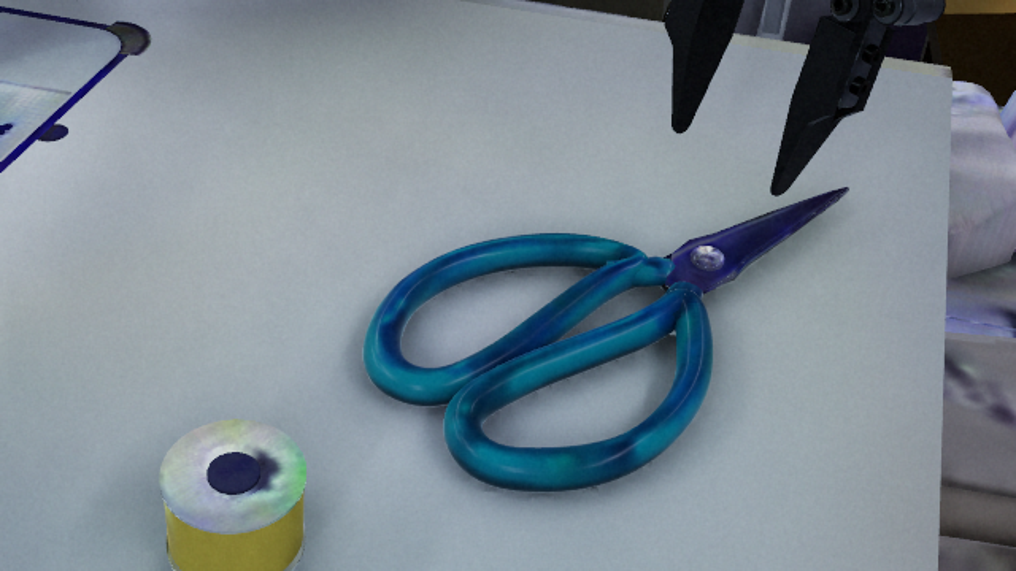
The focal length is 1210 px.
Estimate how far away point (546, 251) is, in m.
0.421
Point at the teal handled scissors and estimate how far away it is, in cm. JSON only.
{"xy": [724, 260], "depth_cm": 42.1}
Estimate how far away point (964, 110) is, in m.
0.901
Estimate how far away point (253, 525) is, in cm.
30.2
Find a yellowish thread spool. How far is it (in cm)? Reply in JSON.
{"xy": [238, 521], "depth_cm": 30.3}
